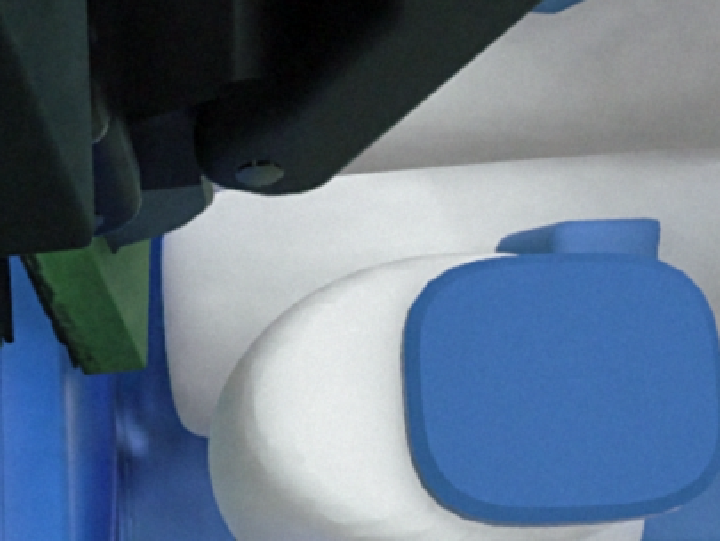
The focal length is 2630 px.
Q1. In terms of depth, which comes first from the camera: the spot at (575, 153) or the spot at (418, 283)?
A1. the spot at (418, 283)

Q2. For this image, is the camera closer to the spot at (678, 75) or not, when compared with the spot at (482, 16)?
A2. no

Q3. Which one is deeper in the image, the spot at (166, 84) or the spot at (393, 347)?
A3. the spot at (166, 84)

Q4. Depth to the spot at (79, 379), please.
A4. 295 mm

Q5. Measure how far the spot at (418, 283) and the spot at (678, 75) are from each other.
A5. 117 mm

